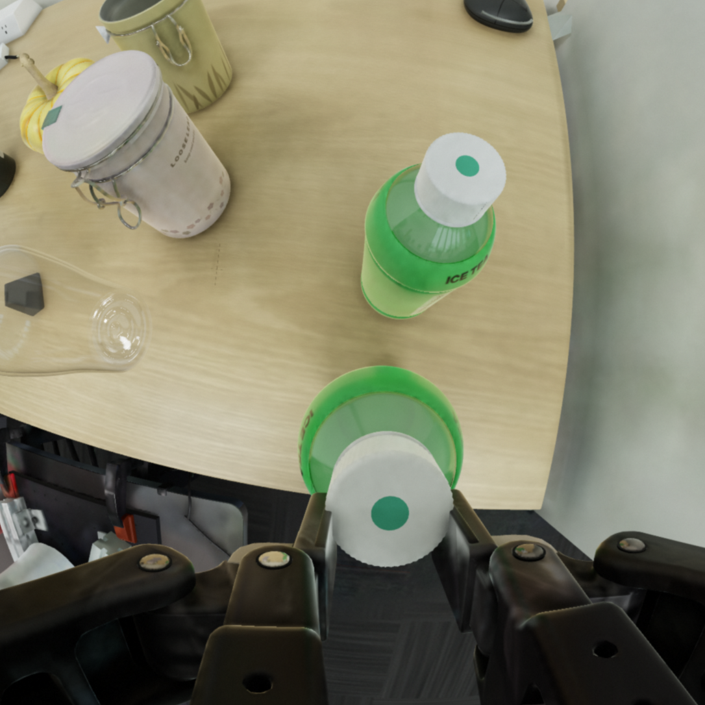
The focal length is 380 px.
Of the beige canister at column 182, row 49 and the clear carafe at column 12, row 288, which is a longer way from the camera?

beige canister

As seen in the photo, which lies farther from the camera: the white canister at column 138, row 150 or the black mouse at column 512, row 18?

black mouse

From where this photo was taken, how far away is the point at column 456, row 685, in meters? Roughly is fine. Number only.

1.11

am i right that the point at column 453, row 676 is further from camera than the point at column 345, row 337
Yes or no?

Yes

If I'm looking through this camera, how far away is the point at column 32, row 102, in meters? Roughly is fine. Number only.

0.26

